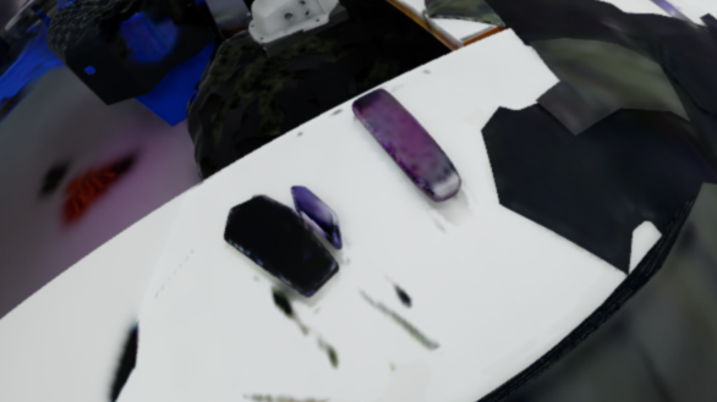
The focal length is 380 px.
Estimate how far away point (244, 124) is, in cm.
120.3
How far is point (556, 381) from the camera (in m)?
0.29
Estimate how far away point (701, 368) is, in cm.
22.2
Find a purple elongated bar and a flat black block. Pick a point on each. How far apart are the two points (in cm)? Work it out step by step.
Purple elongated bar: pixel (405, 147), depth ≈ 52.0 cm
Flat black block: pixel (264, 218), depth ≈ 56.7 cm
Offset across the image ≈ 23.0 cm
Depth offset = 56.7 - 52.0 = 4.7 cm
Straight-line distance = √(offset across the image² + depth offset²) = √(23.0² + 4.7²) = 23.5 cm
